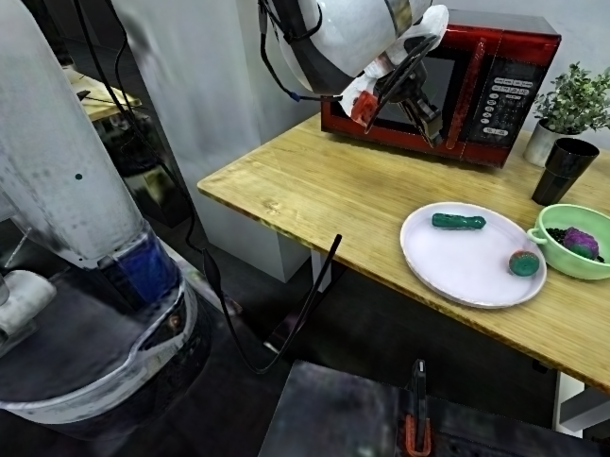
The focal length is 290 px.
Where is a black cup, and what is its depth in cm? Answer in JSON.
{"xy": [549, 190], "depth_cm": 61.5}
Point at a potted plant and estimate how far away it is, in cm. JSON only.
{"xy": [556, 126], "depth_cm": 66.4}
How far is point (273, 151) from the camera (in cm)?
78.6
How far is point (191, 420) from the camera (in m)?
1.039
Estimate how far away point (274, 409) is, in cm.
107.1
